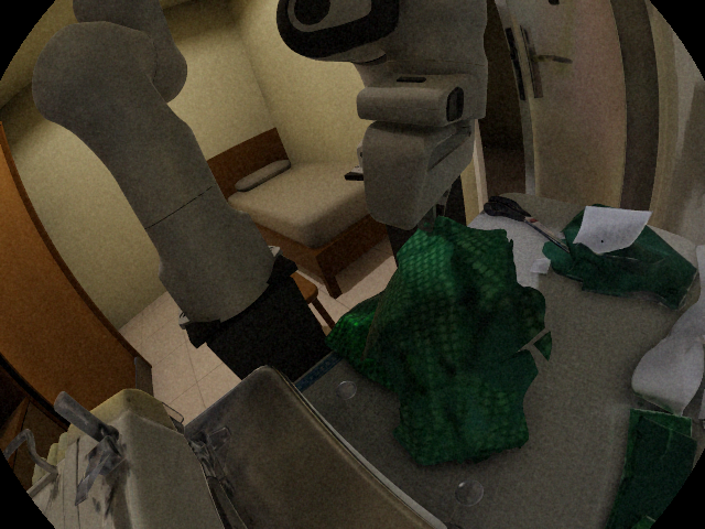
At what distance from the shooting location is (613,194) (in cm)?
76.5

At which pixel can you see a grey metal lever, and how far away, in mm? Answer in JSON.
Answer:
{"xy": [112, 449], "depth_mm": 61}

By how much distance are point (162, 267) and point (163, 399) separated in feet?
5.54

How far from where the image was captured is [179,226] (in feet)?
0.82

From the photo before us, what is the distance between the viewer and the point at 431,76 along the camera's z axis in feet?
0.52

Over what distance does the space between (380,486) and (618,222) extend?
43.8 centimetres

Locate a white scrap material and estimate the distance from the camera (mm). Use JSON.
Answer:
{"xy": [641, 369], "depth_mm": 152}

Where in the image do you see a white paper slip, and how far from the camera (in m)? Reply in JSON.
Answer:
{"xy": [611, 237], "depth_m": 0.265}

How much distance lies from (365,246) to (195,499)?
64.02 inches

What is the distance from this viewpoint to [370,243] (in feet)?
5.60

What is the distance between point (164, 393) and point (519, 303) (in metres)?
1.98

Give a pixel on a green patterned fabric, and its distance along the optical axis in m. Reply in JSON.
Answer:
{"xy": [440, 368], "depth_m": 0.202}

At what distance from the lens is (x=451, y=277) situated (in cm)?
23.5

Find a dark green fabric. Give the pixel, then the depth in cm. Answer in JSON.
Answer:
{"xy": [551, 251], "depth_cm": 36.0}

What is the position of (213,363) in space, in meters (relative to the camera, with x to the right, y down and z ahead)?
(-0.879, 0.622, 1.499)

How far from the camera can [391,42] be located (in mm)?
161

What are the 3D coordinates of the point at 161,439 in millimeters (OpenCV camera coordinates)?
(-101, 92, 99)

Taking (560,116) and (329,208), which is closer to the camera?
(560,116)

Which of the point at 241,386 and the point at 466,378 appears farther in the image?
the point at 241,386

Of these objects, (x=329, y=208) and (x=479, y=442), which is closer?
(x=479, y=442)

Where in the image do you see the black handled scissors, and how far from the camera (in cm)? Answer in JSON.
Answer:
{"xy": [528, 219], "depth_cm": 43.5}

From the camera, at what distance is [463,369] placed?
7.62 inches

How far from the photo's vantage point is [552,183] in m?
0.59
